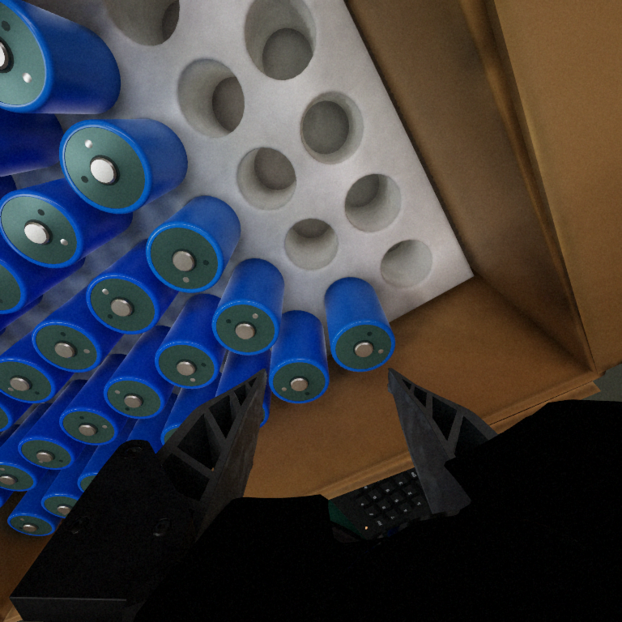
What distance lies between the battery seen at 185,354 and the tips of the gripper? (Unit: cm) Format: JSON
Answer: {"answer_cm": 10.2}
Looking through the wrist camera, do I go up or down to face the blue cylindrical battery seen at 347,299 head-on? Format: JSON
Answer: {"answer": "up"}
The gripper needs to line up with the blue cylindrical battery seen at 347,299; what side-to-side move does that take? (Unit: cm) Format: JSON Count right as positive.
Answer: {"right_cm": 1.7}
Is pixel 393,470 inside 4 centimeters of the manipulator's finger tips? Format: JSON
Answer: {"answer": false}
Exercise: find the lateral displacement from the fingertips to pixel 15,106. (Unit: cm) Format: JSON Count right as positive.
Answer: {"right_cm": -13.0}
